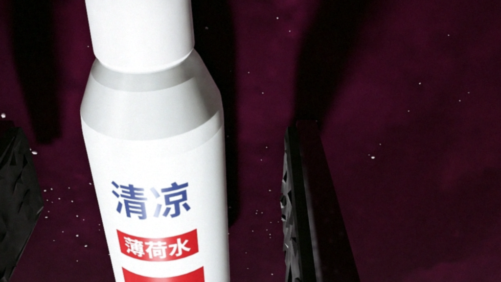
axial distance tip to the spot at pixel (48, 28): 1.3 centimetres.
tool tip to the spot at pixel (305, 30) along axis: 1.3 centimetres.
the spot at pixel (305, 30) offset from gripper (L/R): Right: 3.2 centimetres.
hand lateral shift for the spot at pixel (399, 275): Right: 6.4 centimetres.
the spot at pixel (399, 275) ahead of fingertips along the tool axis: 1.4 centimetres.
the spot at pixel (48, 28) horizontal side vs hand: Left.
